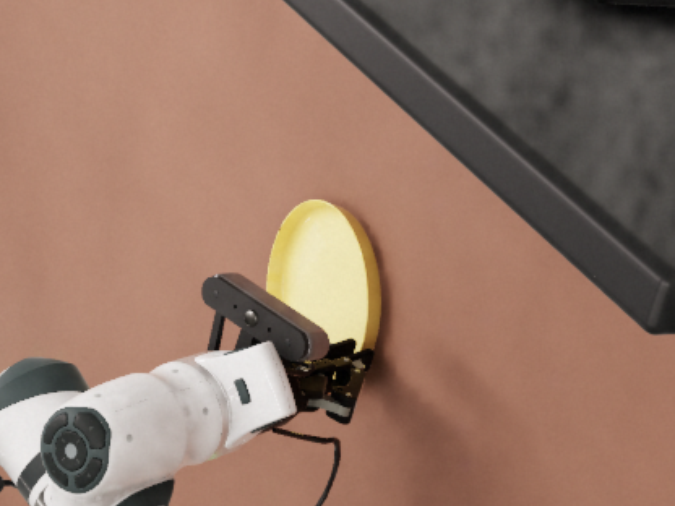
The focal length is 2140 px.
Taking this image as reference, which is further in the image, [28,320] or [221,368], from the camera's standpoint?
[28,320]

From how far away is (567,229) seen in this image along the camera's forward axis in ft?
2.968

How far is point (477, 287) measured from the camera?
5.975ft

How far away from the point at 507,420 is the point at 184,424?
0.276 metres

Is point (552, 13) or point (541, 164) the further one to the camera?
point (552, 13)

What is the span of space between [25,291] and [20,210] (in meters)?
0.101

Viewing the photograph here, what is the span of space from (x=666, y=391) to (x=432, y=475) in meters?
0.328

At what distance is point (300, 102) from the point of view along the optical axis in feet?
6.778

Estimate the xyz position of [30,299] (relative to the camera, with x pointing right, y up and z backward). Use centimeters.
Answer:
(-37.9, -5.7, -262.8)

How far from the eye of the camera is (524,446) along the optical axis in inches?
69.60

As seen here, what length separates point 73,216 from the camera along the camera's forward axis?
251.4cm

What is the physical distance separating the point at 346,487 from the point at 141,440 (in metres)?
0.377

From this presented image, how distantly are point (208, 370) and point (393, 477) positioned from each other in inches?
10.36

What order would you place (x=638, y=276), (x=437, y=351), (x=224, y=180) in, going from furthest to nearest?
1. (x=224, y=180)
2. (x=437, y=351)
3. (x=638, y=276)

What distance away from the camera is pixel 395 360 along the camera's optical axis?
193.2 centimetres

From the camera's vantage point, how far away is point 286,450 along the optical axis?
2101mm

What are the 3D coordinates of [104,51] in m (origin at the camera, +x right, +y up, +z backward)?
(-0.265, 0.230, -2.435)

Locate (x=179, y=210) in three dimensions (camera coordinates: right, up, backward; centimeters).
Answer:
(-16.9, 4.6, -228.6)

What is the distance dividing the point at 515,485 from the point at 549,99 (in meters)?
0.833

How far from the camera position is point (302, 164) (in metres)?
2.065

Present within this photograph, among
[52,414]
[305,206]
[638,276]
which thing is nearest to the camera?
[638,276]

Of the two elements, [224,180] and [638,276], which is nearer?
[638,276]

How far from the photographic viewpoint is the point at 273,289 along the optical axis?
208.7cm
